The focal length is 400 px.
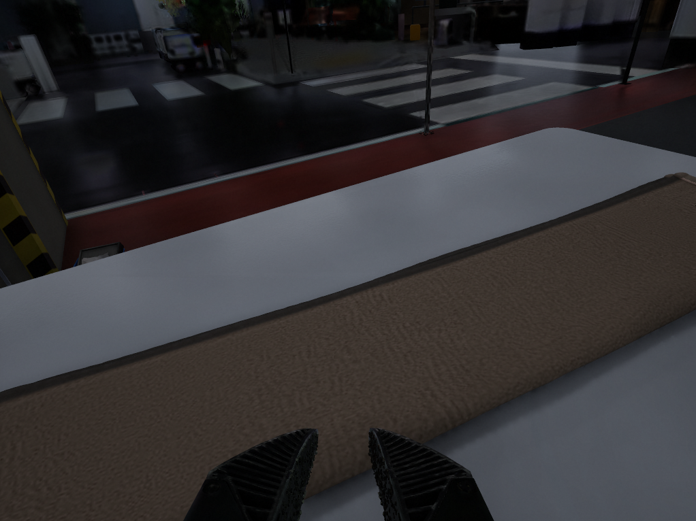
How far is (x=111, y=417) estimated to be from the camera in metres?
0.27

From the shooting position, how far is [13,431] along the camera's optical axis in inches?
10.27

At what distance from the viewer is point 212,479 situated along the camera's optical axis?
12.6 centimetres

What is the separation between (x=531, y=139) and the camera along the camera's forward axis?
2.357 feet

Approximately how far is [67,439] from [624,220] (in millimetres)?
551

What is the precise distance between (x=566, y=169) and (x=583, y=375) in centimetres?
41.1

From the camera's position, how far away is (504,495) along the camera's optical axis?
222 mm

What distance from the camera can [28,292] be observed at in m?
0.41

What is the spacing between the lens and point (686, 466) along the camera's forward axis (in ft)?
0.75

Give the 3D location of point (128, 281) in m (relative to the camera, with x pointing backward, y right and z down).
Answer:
(-0.420, -0.232, 0.022)

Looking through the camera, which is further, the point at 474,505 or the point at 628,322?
the point at 628,322

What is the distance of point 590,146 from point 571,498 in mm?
626

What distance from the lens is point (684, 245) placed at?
39.8 cm

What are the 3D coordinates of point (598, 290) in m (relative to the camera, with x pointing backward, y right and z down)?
(-0.347, 0.218, 0.026)

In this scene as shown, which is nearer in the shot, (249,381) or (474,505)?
(474,505)

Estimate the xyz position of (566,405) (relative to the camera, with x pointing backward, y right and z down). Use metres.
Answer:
(-0.267, 0.147, 0.098)

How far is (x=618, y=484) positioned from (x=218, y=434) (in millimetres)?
237

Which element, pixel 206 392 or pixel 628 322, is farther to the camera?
pixel 628 322

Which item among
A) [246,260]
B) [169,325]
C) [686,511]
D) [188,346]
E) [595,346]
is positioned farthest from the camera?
[246,260]

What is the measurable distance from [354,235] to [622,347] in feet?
0.92

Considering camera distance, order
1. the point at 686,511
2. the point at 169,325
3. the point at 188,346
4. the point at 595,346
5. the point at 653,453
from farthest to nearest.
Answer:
1. the point at 169,325
2. the point at 188,346
3. the point at 595,346
4. the point at 653,453
5. the point at 686,511

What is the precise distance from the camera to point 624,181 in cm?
54.9

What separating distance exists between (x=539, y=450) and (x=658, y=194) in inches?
16.55
